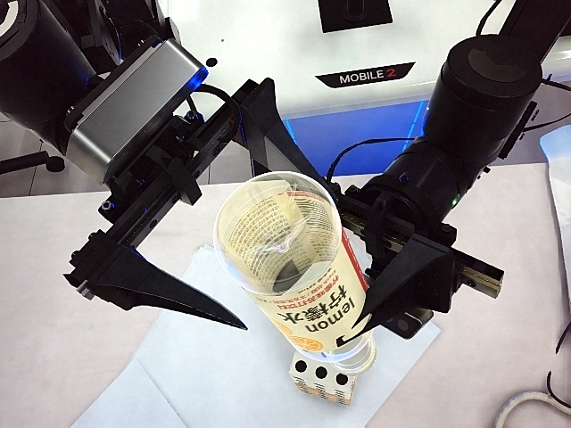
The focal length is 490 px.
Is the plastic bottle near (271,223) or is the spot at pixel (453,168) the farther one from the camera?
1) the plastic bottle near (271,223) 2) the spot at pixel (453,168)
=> 2)
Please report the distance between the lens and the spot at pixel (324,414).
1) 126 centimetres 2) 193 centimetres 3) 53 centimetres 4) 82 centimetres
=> 3)
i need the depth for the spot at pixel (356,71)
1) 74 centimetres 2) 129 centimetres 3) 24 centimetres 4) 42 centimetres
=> 1)
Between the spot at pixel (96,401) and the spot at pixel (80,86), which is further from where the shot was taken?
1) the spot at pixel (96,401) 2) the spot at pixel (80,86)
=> 1)
